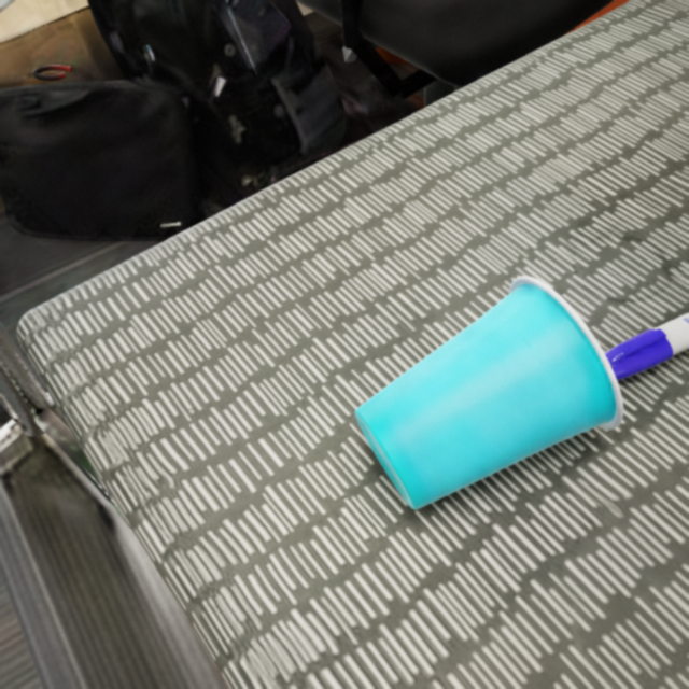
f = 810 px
Compared with pixel (94, 676), is pixel (339, 603) closer to the camera? (yes/no)
Yes.
The blue cup seen at (516, 396) from pixel (94, 676), distance, in mm? Just the number.
812
Measure the straight-line distance from pixel (461, 113) to pixel (271, 389). Give it in mm. Just the number.
316
